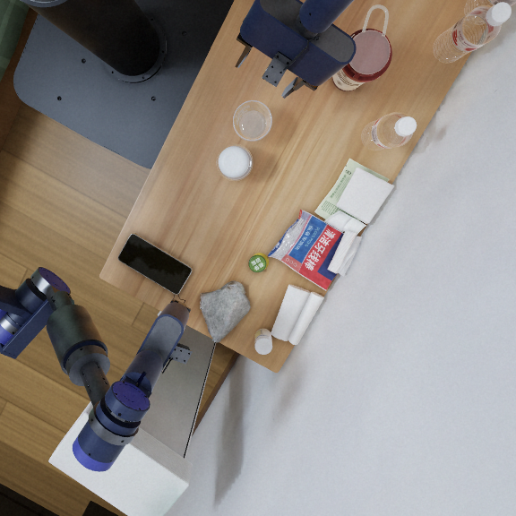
Jaw opening for the clear drinking cup at x=250, y=129?
(A) 0.7 inches (B) 1.2 inches (C) 3.1 inches (D) 1.9 inches
(C)
Need the closer of the grey cloth and the water bottle at x=477, y=33 to the camera.
(A) the grey cloth (B) the water bottle
(B)
I need the actual distance from the black phone at x=135, y=258 to the water bottle at x=477, y=33, not the on-screen one.
(A) 30.8 inches (B) 15.0 inches (C) 7.3 inches
(A)
